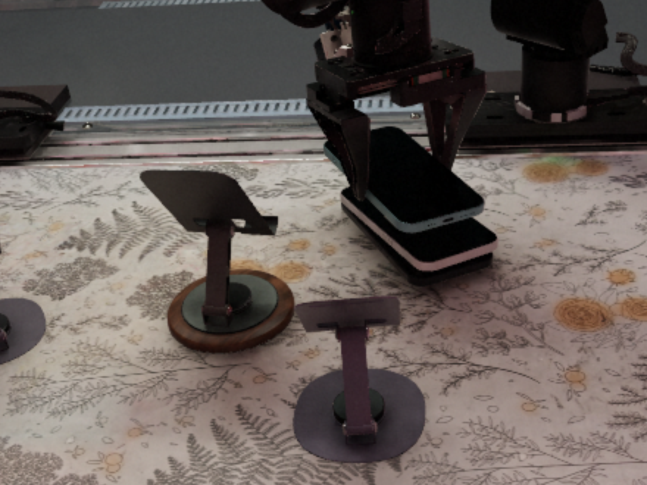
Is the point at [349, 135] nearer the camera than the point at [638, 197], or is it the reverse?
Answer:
The point at [349, 135].
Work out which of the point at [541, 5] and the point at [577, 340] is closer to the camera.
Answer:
The point at [577, 340].
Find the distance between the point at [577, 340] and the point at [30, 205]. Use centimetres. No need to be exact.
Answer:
51 centimetres.
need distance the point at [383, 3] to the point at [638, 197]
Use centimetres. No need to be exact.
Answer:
29 centimetres.
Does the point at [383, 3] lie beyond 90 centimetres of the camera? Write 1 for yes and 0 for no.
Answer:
0
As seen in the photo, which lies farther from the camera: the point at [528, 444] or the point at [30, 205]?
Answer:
The point at [30, 205].
